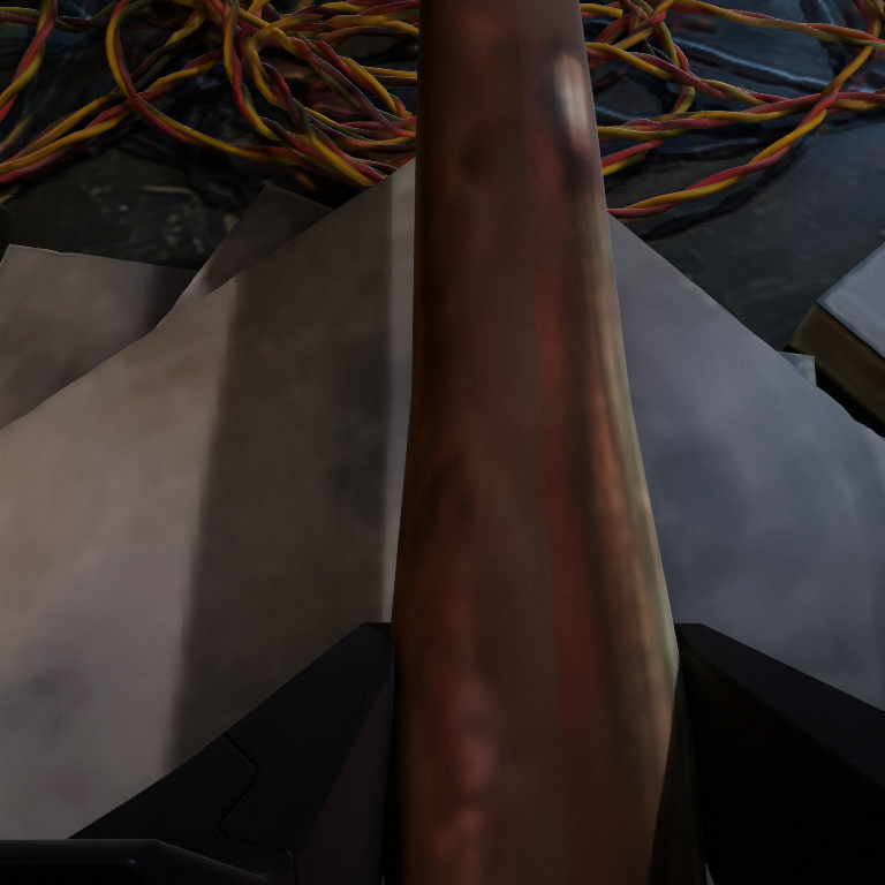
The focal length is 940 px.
Along the gripper's own up/down axis, how far is the tangled extension cord at <372, 15> from the gripper's pointing line? Use a full sentence. According to the wrist camera, the tangled extension cord at <372, 15> sits relative to the claw's center line at 4.1 inches up.
From the fingertips, how far forward (along the gripper axis) is the tangled extension cord at <372, 15>? Use a full sentence. In the pointing direction, the distance still to close between the jaws and the tangled extension cord at <372, 15> is 8.6 inches.
For the tangled extension cord at <372, 15>, what's the left/right correction for the gripper? Use a full sentence. With respect to the gripper tips, the lateral displacement of the tangled extension cord at <372, 15> is 1.0 inches to the left.
